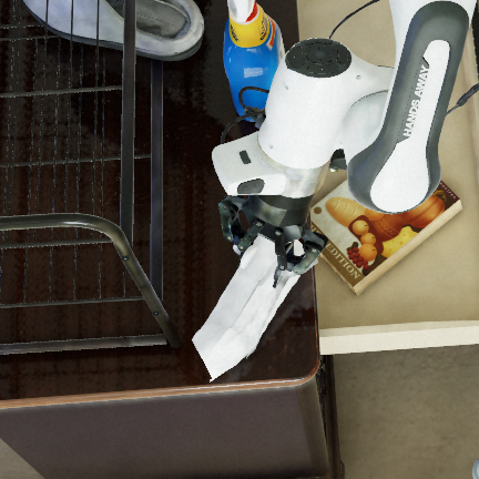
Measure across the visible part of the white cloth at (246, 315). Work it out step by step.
Physical span ≈ 7.3 cm
Edges: (219, 298), (266, 327)
Apparent span = √((266 − 219)² + (327 − 298)²) = 55 px
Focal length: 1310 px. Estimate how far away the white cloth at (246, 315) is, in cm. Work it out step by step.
Depth = focal length × physical span ÷ apparent span = 1310 × 7.3 ÷ 55 = 173.9 cm
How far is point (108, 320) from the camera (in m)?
1.694
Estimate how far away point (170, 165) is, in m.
1.776
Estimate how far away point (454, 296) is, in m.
1.811
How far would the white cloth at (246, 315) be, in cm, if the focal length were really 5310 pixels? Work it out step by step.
Depth = focal length × physical span ÷ apparent span = 5310 × 7.3 ÷ 55 = 704.8 cm
